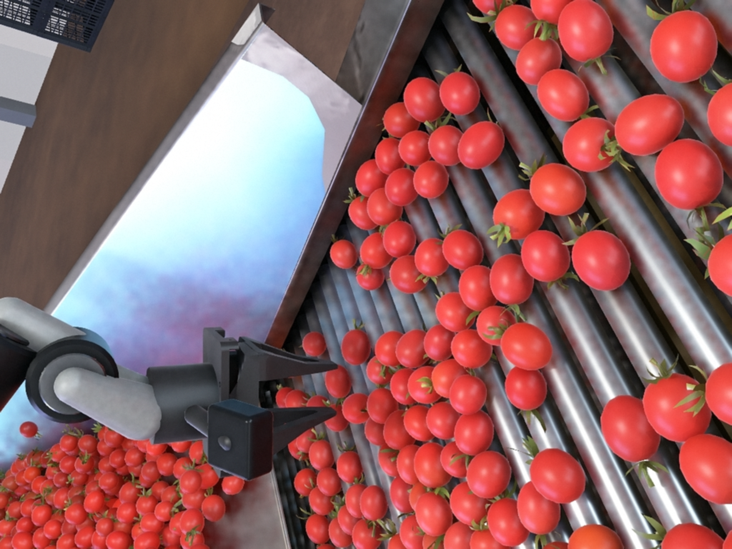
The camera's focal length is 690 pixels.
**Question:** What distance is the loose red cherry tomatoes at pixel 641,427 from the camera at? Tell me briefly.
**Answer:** Around 12.4 inches.

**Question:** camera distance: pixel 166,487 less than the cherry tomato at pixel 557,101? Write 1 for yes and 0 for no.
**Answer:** 0

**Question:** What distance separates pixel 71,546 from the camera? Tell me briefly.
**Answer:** Looks like 34.9 inches.

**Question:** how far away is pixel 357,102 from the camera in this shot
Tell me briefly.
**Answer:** Around 20.8 inches.

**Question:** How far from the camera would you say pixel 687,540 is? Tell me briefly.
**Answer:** Around 11.4 inches.

